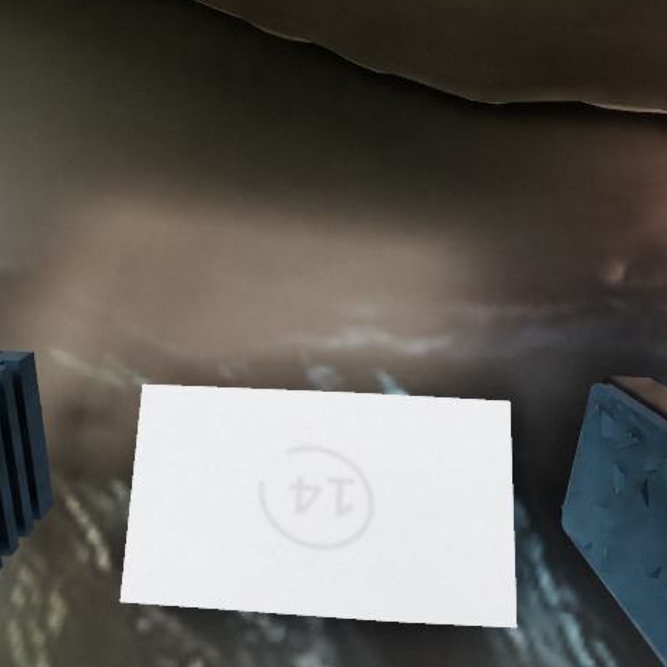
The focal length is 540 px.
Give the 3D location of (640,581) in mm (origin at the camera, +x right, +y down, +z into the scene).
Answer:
(34, 27, 60)

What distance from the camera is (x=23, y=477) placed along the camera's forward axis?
0.067 meters

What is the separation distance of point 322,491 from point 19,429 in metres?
0.044

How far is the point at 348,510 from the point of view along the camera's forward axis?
3.21 inches

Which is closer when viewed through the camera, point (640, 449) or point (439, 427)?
point (640, 449)

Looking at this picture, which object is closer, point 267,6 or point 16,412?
point 16,412

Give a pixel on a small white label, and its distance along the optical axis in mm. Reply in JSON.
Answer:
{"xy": [388, 514], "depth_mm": 82}

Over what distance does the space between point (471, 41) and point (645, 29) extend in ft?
0.067

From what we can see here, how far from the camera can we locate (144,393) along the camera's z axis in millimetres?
86

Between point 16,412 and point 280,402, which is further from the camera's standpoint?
point 280,402

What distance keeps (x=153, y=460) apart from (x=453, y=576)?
5.0 cm

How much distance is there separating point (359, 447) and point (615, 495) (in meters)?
0.035

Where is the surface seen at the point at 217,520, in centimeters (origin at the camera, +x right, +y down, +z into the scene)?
(-1.8, 2.9, 8.1)

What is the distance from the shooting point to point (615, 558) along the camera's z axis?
0.212 feet

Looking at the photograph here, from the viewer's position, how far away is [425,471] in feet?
0.276

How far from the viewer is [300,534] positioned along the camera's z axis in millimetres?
80

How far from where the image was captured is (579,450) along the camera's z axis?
76 mm

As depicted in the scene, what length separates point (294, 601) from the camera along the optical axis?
0.078m
